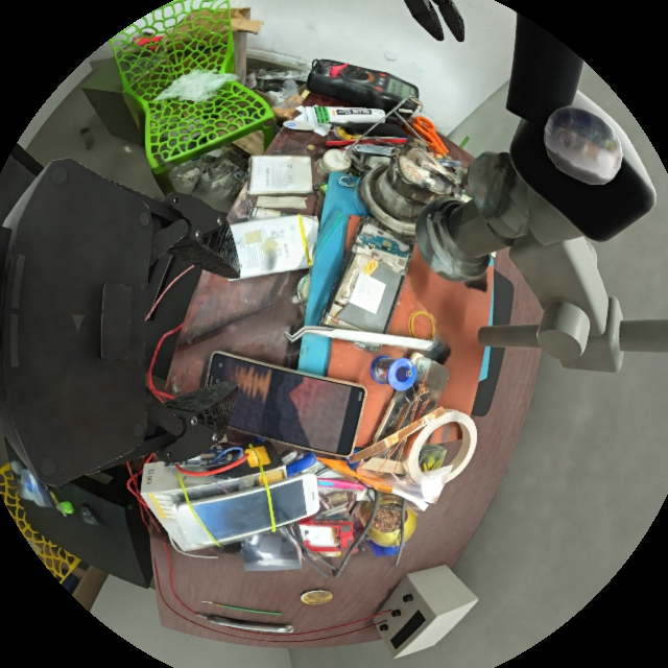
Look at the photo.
Q: Distance of the surface at (x=559, y=355) from the lens, in inches? Digits only.
A: 5.7
Q: Which is closer to the camera if you compare the white battery near (x=297, y=177) and the surface at (x=590, y=311)?
A: surface at (x=590, y=311)
Q: Which is nearest the camera out of the surface at (x=520, y=135) and the white tape roll near (x=466, y=456)?
A: surface at (x=520, y=135)
Q: Which is more close to camera, the surface at (x=376, y=371) or the microscope near (x=544, y=216)?
A: microscope near (x=544, y=216)
Q: distance camera the opened phone near (x=360, y=294)
[inches] Digits only.
A: 10.4
